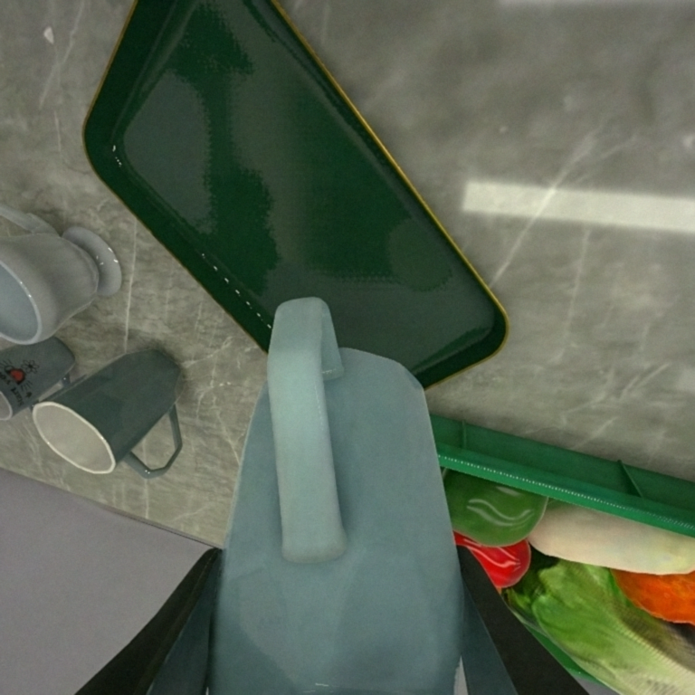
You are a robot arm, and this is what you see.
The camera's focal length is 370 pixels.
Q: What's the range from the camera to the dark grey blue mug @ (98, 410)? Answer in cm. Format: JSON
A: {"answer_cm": 31.5}
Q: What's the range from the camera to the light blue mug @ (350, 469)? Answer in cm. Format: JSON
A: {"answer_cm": 11.1}
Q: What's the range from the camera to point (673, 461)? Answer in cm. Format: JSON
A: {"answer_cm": 29.4}
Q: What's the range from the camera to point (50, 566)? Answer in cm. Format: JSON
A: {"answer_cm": 56.6}
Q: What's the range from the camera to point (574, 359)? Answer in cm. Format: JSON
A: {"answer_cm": 27.7}
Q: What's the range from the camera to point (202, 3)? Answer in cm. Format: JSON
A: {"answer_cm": 23.0}
